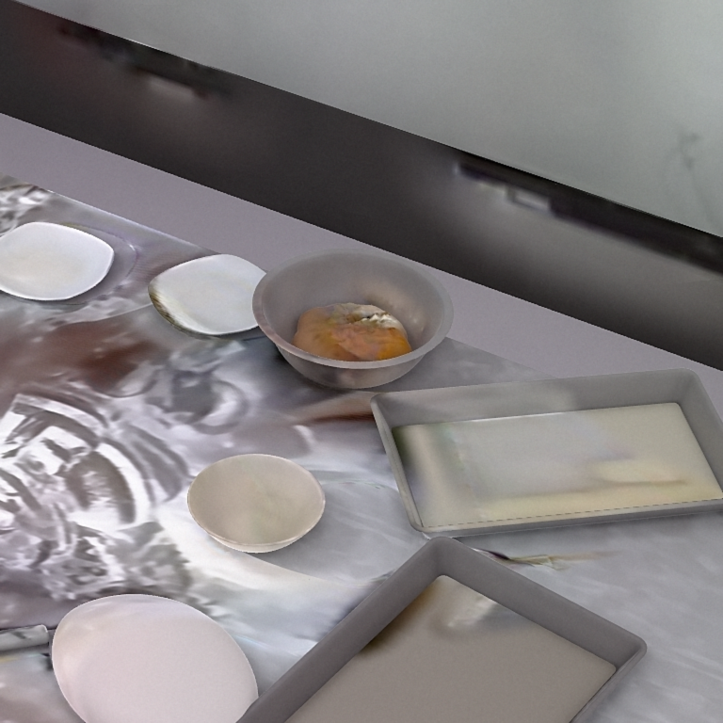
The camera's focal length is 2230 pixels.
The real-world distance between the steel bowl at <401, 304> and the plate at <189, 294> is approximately 0.3 meters.
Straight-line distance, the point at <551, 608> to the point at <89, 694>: 0.6 meters.
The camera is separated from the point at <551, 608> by 2.8 meters.
